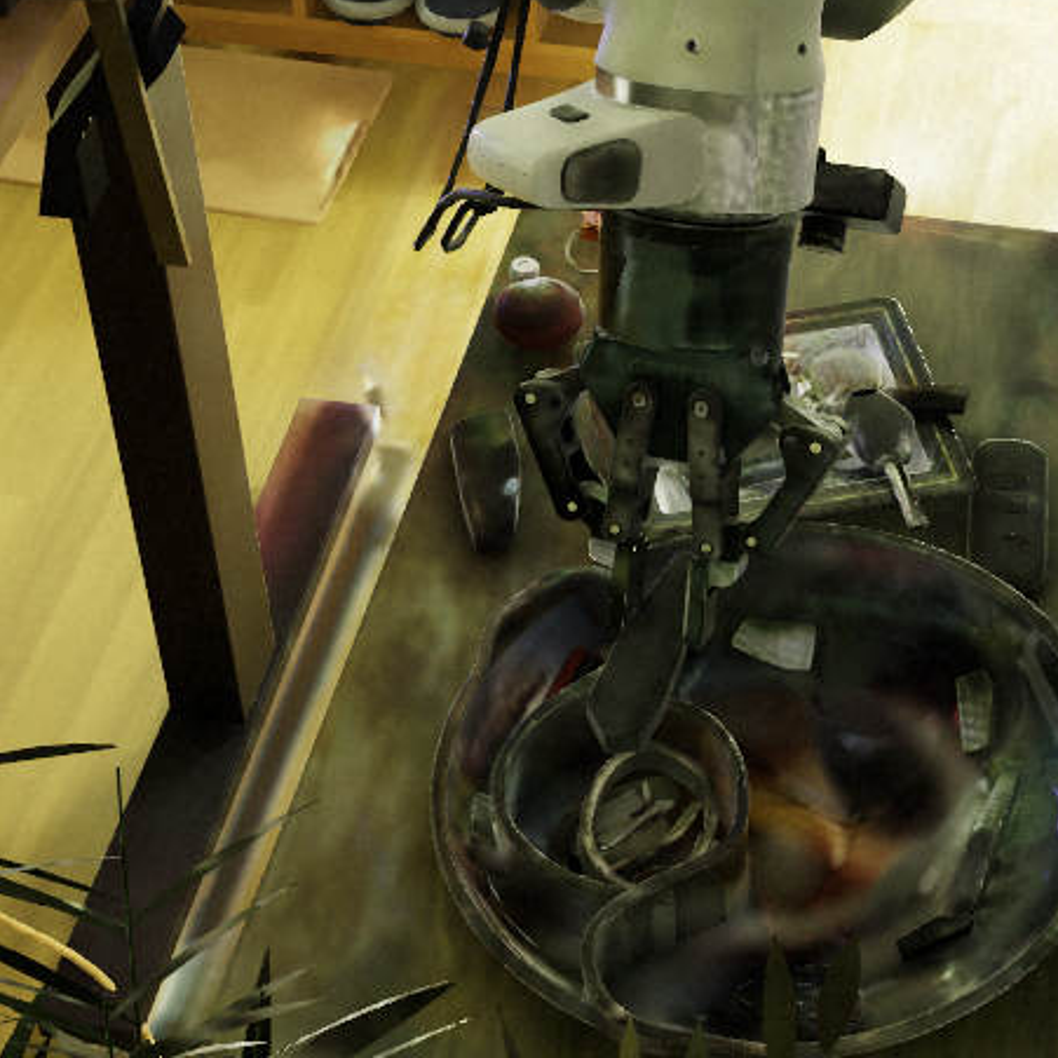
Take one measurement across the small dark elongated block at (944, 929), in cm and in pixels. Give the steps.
Actual size ≈ 3.3 cm
Edge pixels: (898, 950), (973, 917)
Size in the image = √((973 - 898)² + (950 - 917)²) = 82 px
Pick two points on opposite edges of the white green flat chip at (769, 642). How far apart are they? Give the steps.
Actual size ≈ 3.6 cm
Edge pixels: (731, 638), (813, 648)
Size in the image = √((813 - 731)² + (648 - 638)²) = 83 px
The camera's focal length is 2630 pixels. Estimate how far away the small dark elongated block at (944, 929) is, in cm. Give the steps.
Distance = focal length · actual size / size in the image = 2630 · 3.3 / 82 = 105.8 cm
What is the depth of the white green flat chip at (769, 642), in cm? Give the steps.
Distance = focal length · actual size / size in the image = 2630 · 3.6 / 83 = 114.1 cm
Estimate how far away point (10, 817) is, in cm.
207.1
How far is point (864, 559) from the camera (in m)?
1.157
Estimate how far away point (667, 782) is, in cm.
109.6
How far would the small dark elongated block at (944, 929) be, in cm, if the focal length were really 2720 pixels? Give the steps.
Distance = focal length · actual size / size in the image = 2720 · 3.3 / 82 = 109.5 cm
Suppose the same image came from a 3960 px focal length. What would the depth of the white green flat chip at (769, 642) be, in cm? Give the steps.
Distance = focal length · actual size / size in the image = 3960 · 3.6 / 83 = 171.8 cm
